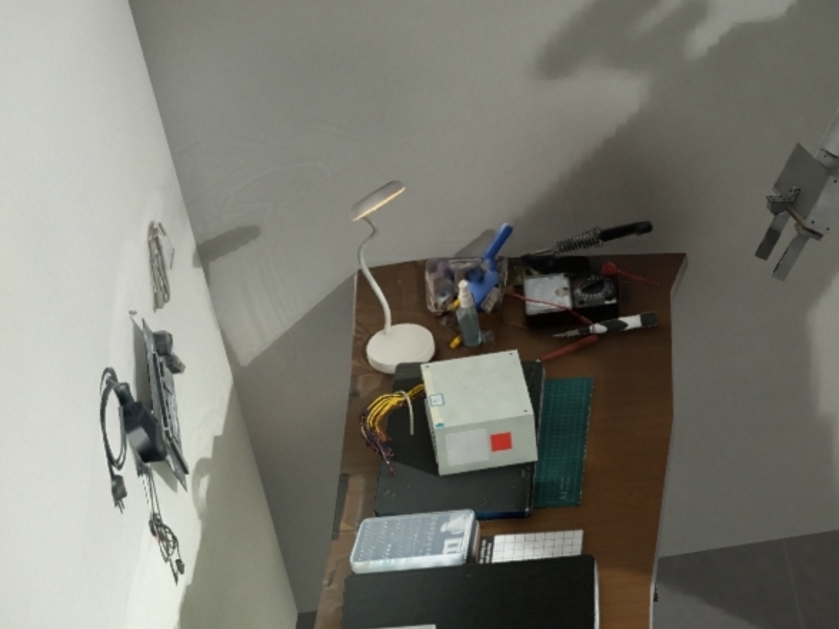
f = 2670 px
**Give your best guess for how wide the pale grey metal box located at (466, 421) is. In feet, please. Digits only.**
0.5

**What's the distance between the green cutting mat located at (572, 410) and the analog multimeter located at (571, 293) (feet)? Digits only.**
0.9

